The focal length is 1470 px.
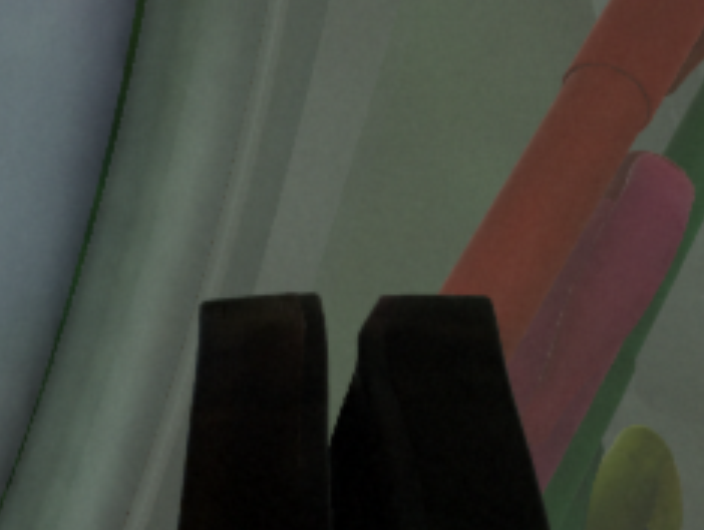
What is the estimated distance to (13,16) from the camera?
103 millimetres

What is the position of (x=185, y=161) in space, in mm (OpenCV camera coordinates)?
(-13, -8, 111)

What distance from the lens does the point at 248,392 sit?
8.0 centimetres

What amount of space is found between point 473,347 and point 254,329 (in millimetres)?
13

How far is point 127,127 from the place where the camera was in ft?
0.361

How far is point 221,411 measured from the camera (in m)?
0.079

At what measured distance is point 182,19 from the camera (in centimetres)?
10.8

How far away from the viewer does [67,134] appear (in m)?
0.109

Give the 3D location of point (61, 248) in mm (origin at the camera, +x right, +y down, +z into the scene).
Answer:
(-22, -1, 111)

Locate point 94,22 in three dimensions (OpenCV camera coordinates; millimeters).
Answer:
(-19, -18, 109)

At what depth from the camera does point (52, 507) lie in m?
0.108

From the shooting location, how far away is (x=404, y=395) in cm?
7.9

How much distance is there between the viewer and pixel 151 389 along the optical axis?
0.115 m
